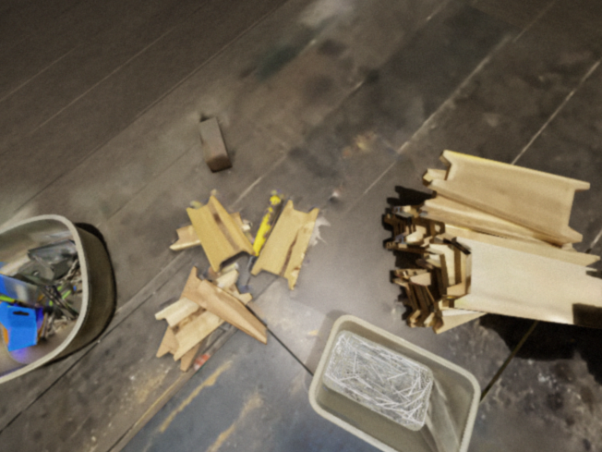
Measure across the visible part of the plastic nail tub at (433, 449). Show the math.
True size: about 12.7 cm
Opposite edges: (374, 446), (421, 347)
Size in the image = sqrt((421 - 374)^2 + (446 - 347)^2) = 110 px
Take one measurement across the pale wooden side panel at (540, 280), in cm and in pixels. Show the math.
True size: about 7.0 cm
Opposite edges: (535, 319), (544, 257)
Size in the image = sqrt((544 - 535)^2 + (319 - 257)^2) = 63 px
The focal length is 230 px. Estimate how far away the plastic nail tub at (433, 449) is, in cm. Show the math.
Distance = focal length * true size / size in the image = 230 * 12.7 / 110 = 26.6 cm
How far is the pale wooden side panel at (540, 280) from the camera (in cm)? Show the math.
Distance = focal length * true size / size in the image = 230 * 7.0 / 63 = 25.6 cm
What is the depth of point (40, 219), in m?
0.398
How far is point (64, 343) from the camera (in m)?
0.333
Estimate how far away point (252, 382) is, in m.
0.350
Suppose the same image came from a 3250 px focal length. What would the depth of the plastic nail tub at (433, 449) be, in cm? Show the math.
Distance = focal length * true size / size in the image = 3250 * 12.7 / 110 = 375.2 cm
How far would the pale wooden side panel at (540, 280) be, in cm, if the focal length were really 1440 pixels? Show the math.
Distance = focal length * true size / size in the image = 1440 * 7.0 / 63 = 160.0 cm
